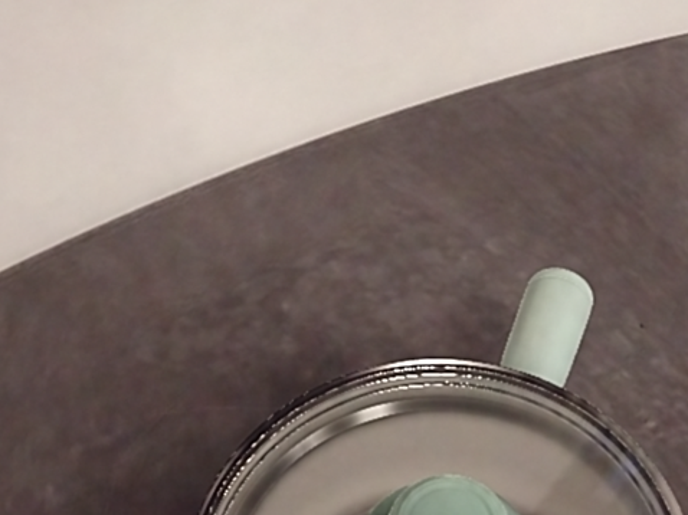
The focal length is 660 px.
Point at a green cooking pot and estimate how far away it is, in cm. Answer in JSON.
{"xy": [559, 331], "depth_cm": 27.3}
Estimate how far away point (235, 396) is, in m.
0.395
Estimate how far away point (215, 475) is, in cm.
36.0
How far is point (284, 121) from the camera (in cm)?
53.8
